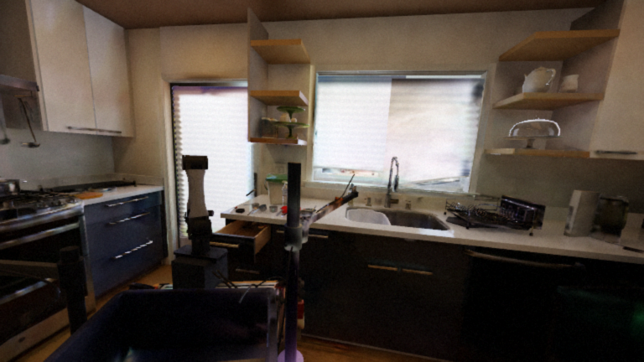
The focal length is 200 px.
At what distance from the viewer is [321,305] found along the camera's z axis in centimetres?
135.1

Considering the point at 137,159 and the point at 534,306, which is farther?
the point at 137,159

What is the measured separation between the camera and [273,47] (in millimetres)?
1502

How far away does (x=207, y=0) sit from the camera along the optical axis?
1538 mm

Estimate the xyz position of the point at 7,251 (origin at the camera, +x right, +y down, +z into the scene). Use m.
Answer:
(-1.764, 0.397, 1.128)

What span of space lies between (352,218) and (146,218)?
201.4cm

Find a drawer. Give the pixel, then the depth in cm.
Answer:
[111,268], 172.1 cm

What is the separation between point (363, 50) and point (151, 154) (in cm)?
235.4

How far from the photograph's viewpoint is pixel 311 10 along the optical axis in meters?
1.588

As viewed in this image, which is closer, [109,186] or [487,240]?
[487,240]

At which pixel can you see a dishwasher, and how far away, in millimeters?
(501, 292), 1167 millimeters

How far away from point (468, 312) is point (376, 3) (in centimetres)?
216.4

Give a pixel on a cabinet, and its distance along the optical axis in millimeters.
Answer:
(353,312), 1323 millimeters

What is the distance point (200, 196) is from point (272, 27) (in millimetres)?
1695

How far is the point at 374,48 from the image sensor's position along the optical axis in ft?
5.442

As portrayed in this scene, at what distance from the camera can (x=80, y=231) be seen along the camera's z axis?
56.63 inches

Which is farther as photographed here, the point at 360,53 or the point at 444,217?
the point at 360,53

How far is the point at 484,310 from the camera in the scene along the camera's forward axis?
1195 mm

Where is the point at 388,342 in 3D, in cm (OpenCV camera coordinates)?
(43.5, 105.2, 131.3)

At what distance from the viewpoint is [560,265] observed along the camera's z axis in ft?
3.414
